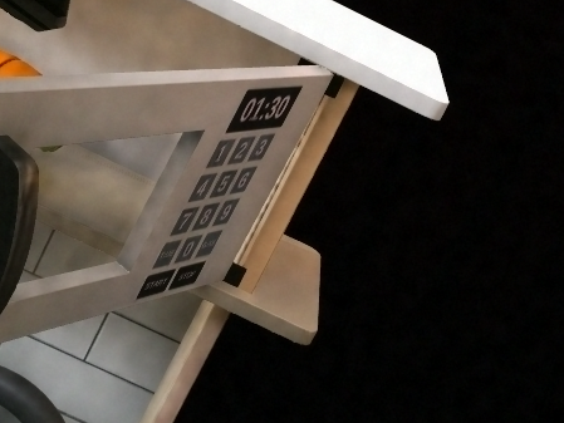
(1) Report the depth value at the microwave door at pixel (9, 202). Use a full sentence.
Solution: The microwave door at pixel (9, 202) sits 0.51m from the camera.
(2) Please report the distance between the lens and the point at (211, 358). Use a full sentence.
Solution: In this image, the depth of the point at (211, 358) is roughly 1.73m.
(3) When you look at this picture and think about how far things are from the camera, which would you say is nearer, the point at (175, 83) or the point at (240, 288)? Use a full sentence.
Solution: Of the point at (175, 83) and the point at (240, 288), nearest the camera position is the point at (175, 83).
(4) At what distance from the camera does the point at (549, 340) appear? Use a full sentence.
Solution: Relative to the camera, the point at (549, 340) sits at a depth of 1.70m.
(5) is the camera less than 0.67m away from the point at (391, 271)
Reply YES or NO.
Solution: NO.
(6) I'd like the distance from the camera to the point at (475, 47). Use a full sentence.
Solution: The camera is separated from the point at (475, 47) by 1.59m.
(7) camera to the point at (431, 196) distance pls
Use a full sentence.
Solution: The estimated depth of the point at (431, 196) from the camera is 1.64m.
